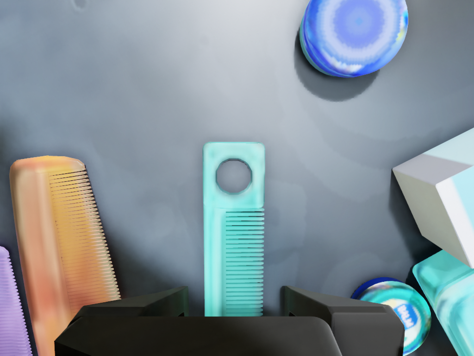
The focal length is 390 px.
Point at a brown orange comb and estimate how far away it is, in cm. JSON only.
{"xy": [55, 287], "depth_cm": 18.4}
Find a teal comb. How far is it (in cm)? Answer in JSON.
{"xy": [219, 278], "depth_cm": 18.6}
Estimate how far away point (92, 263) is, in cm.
18.4
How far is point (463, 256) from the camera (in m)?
0.15
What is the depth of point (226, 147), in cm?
17.5
